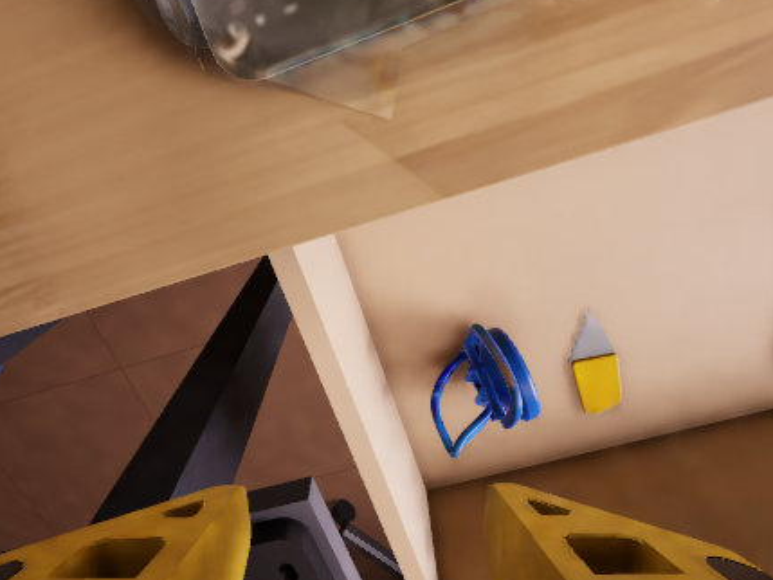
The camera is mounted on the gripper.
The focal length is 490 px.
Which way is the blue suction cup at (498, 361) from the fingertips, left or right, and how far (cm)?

6.7 to the right

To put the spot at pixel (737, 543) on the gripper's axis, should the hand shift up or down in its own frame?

down

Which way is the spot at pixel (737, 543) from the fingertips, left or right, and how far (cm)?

19.8 to the right

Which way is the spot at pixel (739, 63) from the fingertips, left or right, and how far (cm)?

9.2 to the right

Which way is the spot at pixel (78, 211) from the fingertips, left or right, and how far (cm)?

8.0 to the left

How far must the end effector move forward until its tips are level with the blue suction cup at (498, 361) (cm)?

15.0

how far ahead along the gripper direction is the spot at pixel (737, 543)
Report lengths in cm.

12.0

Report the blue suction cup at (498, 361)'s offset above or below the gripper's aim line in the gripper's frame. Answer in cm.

5.1 down

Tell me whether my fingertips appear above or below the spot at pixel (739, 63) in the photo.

below

